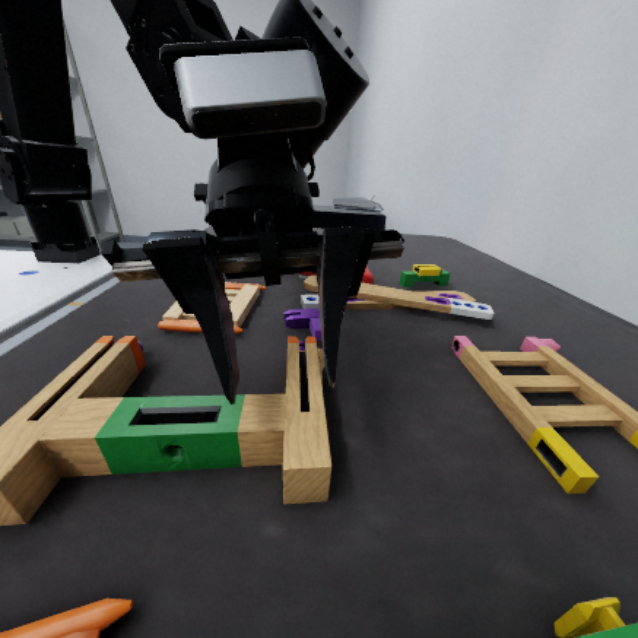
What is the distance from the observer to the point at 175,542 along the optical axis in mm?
134

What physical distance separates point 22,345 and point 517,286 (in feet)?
2.19

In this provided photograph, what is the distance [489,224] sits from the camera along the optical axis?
0.73 m

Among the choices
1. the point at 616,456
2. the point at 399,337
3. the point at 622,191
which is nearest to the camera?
the point at 616,456

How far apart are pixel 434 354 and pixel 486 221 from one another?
623 millimetres

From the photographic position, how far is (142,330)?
0.31m

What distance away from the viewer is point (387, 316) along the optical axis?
0.37 m

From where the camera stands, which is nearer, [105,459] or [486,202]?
[105,459]

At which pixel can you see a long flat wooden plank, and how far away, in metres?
(408, 300), 0.369 metres

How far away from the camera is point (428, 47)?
3.828 feet

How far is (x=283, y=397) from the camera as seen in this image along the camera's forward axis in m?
0.18

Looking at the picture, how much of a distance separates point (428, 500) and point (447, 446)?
0.04m

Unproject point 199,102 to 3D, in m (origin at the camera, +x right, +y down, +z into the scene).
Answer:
(-0.047, -0.086, 0.124)

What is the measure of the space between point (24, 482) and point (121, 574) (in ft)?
0.21

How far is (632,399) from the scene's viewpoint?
0.24 metres

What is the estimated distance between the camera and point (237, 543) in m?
0.13

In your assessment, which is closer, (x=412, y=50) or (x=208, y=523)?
(x=208, y=523)

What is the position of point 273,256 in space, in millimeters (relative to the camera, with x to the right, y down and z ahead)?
(-24, -34, 165)
